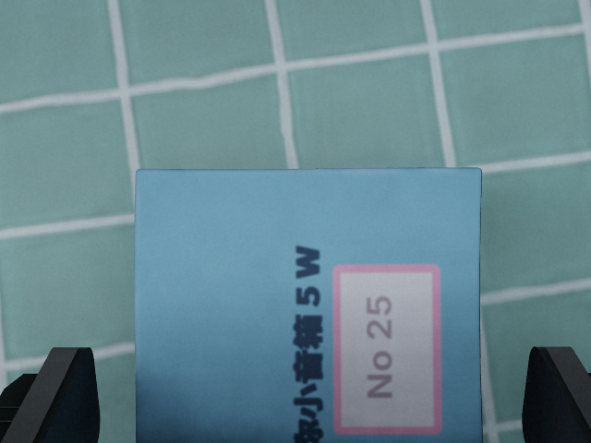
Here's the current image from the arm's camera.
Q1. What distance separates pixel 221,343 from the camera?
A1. 0.158 m

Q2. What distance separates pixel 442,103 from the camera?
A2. 0.246 m

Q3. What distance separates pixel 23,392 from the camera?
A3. 0.146 m

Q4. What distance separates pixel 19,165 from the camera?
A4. 0.245 m

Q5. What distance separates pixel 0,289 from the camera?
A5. 0.244 m

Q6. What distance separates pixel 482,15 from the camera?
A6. 0.247 m

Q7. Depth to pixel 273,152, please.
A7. 0.246 m

